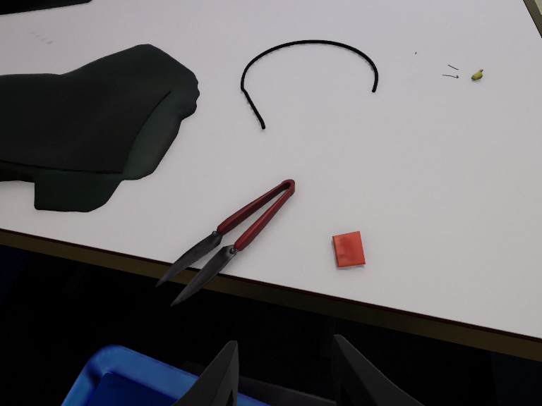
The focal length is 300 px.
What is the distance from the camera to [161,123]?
25.6 cm

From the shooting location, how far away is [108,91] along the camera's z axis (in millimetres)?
298

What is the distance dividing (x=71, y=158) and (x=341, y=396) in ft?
0.85

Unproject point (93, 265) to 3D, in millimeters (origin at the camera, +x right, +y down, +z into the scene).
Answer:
(-606, 213, 1013)

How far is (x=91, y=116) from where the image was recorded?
280 millimetres

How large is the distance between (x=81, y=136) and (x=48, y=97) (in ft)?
0.20

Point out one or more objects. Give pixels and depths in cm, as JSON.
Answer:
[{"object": "red handled thread snips", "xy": [255, 230], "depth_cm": 18.9}, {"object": "fabric panel", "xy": [40, 137], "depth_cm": 26.3}, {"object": "red square block", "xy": [346, 245], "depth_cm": 18.2}]

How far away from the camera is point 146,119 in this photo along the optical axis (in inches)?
10.23

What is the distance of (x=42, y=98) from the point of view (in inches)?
10.93

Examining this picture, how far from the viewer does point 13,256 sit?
1.01 m

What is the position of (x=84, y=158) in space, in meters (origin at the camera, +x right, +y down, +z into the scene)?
(-0.152, -0.036, 0.242)

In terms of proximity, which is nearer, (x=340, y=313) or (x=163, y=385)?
(x=340, y=313)

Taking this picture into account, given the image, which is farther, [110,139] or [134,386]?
[134,386]

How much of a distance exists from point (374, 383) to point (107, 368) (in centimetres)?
24.6

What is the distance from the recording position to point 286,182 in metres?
0.21

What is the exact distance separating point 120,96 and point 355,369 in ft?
1.01

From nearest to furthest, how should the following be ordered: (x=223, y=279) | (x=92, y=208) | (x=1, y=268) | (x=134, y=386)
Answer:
(x=223, y=279) → (x=92, y=208) → (x=134, y=386) → (x=1, y=268)

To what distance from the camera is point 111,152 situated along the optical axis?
0.788 feet
